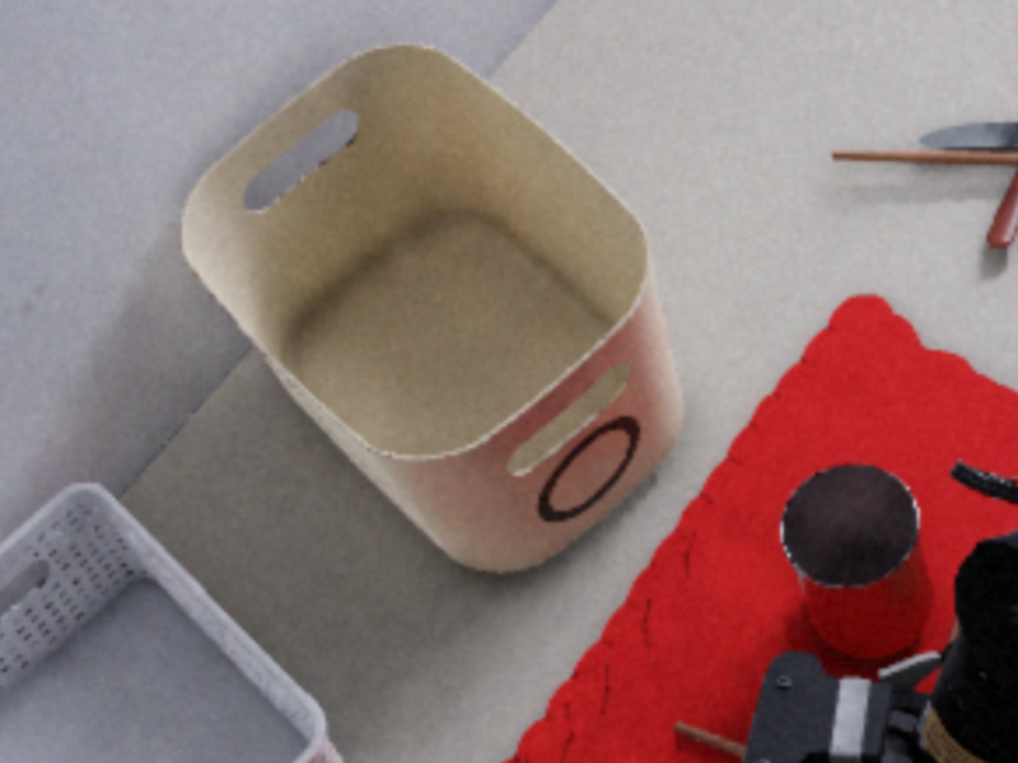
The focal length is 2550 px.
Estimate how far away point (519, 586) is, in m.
1.313
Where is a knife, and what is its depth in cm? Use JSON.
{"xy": [1009, 131], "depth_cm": 142.5}
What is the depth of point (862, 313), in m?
1.373
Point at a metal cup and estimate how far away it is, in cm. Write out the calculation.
Position in the image: (848, 526)
Endpoints: (838, 465), (874, 657)
Span in pixels = √((874 − 838)² + (657 − 465)²) = 195 px
Actual span ≈ 9.6 cm
Depth = focal length × actual span ÷ span in pixels = 2550 × 9.6 ÷ 195 = 125.5 cm
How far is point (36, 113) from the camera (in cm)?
123.1
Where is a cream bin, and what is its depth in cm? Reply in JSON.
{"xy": [550, 407], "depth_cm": 122.3}
